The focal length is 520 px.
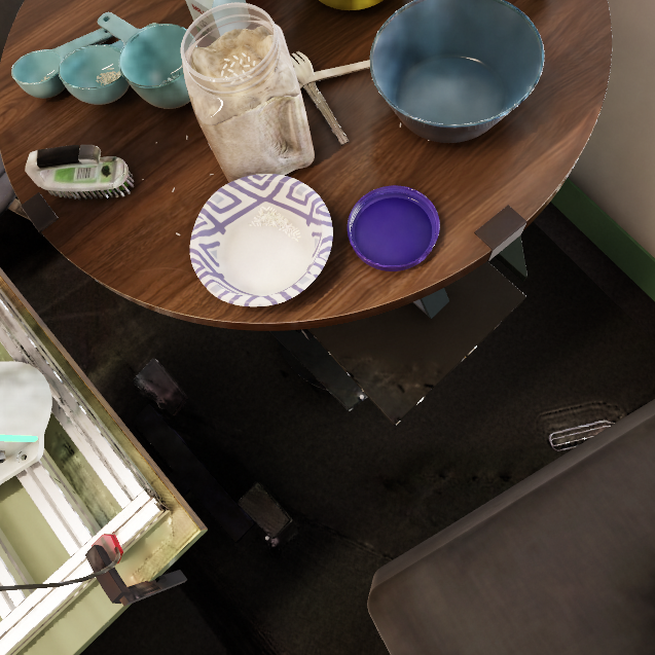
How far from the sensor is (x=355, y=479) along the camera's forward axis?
4.979ft

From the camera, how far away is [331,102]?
614 millimetres

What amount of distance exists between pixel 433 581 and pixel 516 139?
0.860 meters

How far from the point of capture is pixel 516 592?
102.8 cm

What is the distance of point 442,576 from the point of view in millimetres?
1052

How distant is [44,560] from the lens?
2.393 ft

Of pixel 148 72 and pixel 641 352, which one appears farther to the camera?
pixel 641 352

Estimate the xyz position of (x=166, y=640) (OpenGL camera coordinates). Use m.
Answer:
(-0.445, -0.862, -1.447)

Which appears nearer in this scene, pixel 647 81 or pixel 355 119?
pixel 355 119

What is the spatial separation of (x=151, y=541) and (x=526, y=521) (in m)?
0.738

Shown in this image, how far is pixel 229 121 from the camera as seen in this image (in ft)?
1.580

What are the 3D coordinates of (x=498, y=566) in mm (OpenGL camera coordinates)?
(340, -475, -1046)

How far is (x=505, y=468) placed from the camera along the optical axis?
1.481 m

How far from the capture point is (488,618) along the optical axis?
102.1cm

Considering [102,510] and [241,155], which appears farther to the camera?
[102,510]

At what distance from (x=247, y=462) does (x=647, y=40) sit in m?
1.432

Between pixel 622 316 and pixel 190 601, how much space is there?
4.927ft
